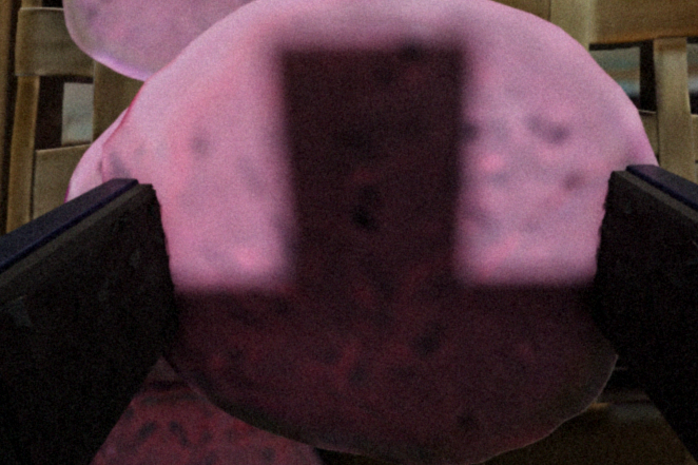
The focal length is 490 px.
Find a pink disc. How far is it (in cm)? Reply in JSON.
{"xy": [377, 120], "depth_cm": 6.9}
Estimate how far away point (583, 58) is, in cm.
6.6
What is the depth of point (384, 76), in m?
0.07
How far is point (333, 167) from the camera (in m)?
0.07
